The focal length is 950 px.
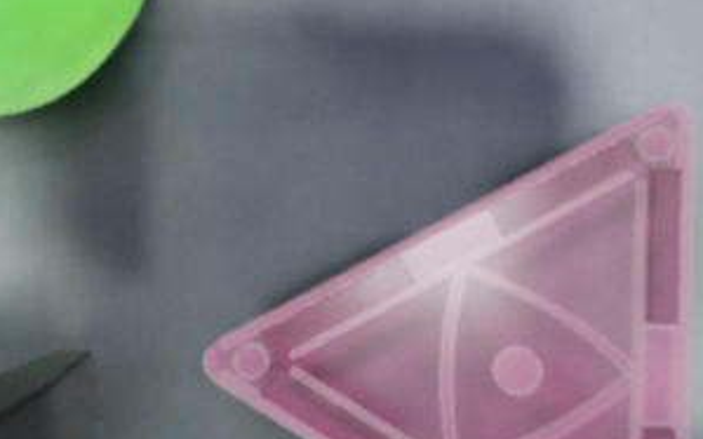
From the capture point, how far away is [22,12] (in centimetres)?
11.0

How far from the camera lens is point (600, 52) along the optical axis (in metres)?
0.128

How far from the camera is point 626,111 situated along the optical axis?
0.128m

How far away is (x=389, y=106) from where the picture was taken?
12.9cm

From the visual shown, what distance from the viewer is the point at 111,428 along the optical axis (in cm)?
13.1

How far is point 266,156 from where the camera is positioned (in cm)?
13.0

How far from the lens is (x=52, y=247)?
131 millimetres

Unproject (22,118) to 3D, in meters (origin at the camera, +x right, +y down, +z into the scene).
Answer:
(-0.045, -0.014, 0.131)

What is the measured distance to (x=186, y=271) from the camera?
0.130m

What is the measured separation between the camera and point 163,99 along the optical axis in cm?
13.0
